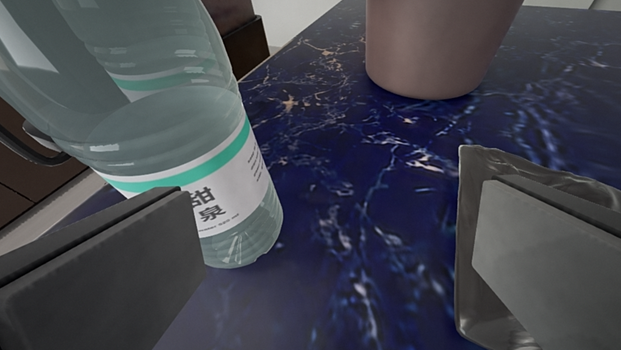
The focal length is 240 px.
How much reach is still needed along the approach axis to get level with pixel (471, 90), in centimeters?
25.0 cm

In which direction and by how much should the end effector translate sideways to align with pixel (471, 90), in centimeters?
Right by 17.2 cm

